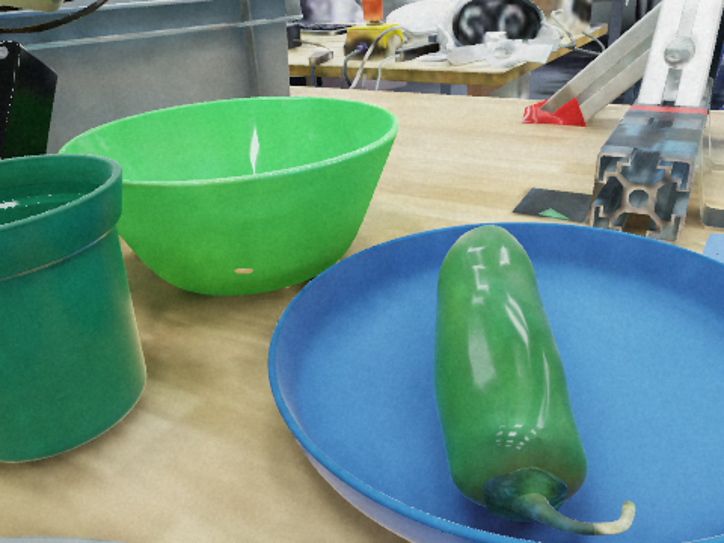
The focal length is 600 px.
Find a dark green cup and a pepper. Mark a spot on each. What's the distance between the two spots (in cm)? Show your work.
Dark green cup: at (6, 367), depth ≈ 17.0 cm
Pepper: at (484, 374), depth ≈ 16.0 cm
Gap in the image plane ≈ 13.3 cm
Depth gap = 17.0 − 16.0 = 1.0 cm
Straight-line distance = √(gap in the image plane² + depth gap²) = √(13.3² + 1.0²) = 13.3 cm
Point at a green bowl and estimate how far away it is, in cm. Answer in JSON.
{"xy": [219, 211], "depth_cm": 23.2}
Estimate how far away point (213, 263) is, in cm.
25.5
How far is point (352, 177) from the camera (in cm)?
25.2
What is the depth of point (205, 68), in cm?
47.8
